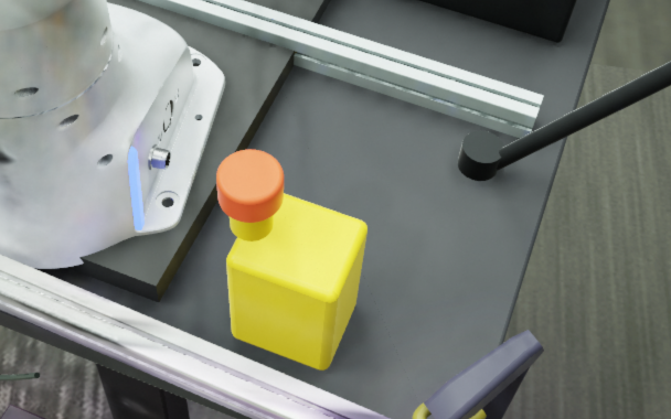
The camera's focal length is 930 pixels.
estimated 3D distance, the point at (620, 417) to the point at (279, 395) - 109 cm
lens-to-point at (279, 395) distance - 58 cm
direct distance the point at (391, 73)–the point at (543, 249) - 105 cm
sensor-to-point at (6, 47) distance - 48 cm
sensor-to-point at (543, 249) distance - 170 cm
